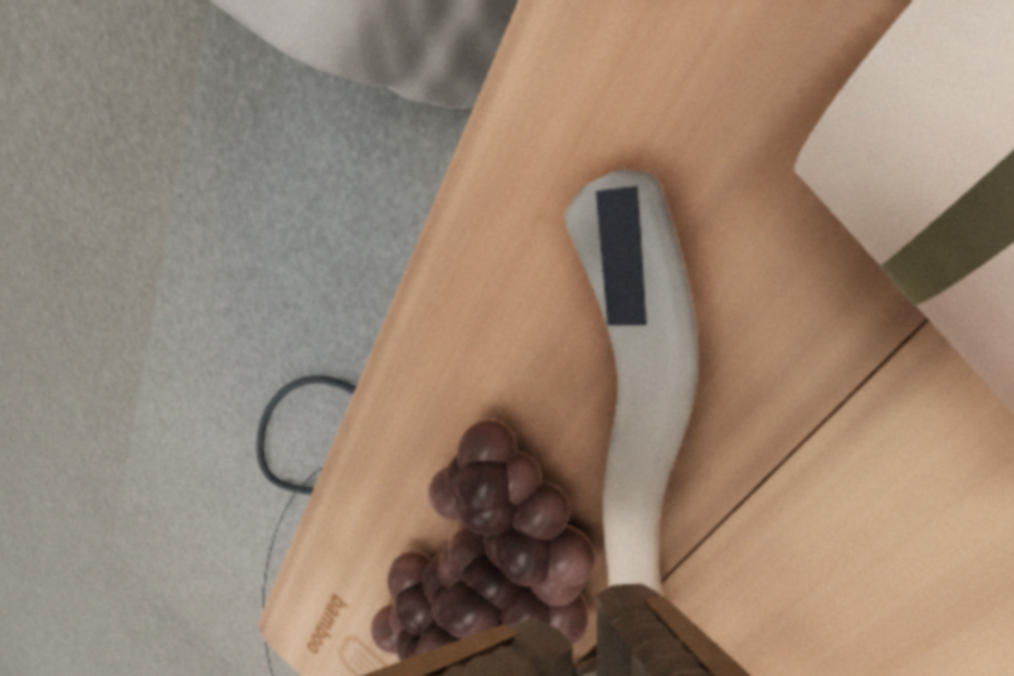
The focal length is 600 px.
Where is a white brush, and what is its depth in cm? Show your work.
Pixel: (649, 434)
Edge pixels: (618, 169), (659, 517)
Apparent span = sqrt((659 - 618)^2 + (517 - 169)^2) = 350 px
Actual span: about 11.1 cm
Distance from the camera = focal length * actual span / apparent span = 600 * 11.1 / 350 = 19.0 cm
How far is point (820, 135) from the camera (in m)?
0.113
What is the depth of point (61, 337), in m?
1.210
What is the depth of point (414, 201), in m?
0.745
